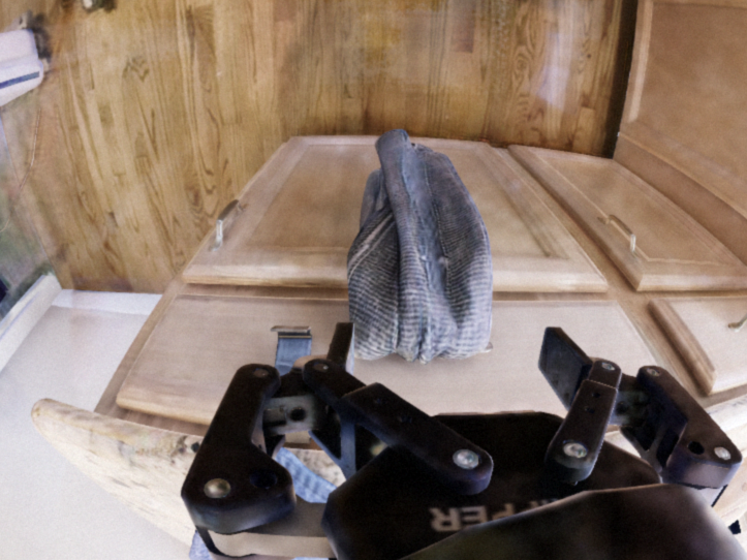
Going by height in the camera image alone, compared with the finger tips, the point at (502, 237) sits higher.
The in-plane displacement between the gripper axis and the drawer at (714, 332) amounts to 0.341 metres to the right and 0.061 metres down.
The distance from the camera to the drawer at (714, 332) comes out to 0.272 metres.
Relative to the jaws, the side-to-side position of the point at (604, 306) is 0.195 metres to the right.
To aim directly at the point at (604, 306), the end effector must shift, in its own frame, down.
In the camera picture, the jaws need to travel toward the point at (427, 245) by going up.
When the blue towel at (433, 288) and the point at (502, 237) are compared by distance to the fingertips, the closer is the blue towel at (433, 288).
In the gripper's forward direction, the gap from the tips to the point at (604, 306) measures 0.152 metres.
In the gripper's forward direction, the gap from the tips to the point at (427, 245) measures 0.132 metres.
